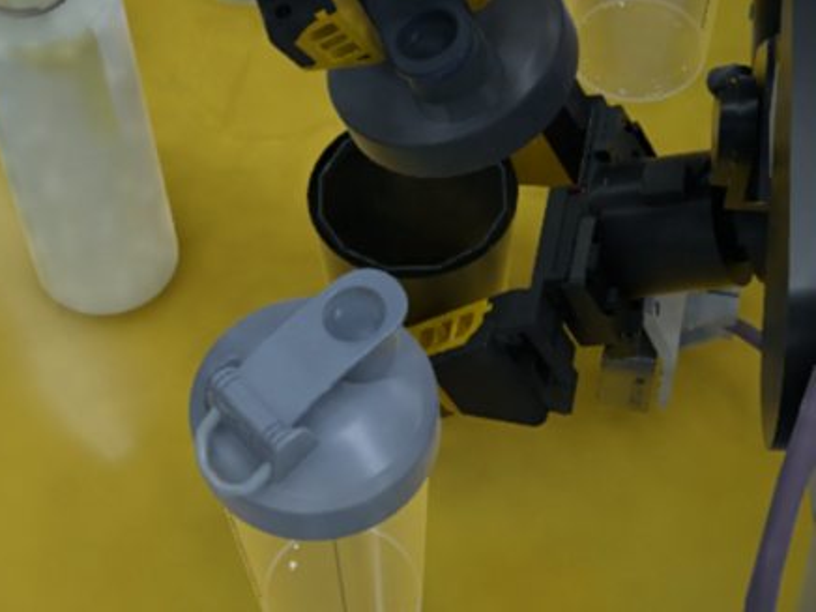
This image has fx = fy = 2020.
The depth of the grey shaker lid at 272,442 is 71.1 cm.
The grey shaker lid at 272,442 measures 9.5 cm across.
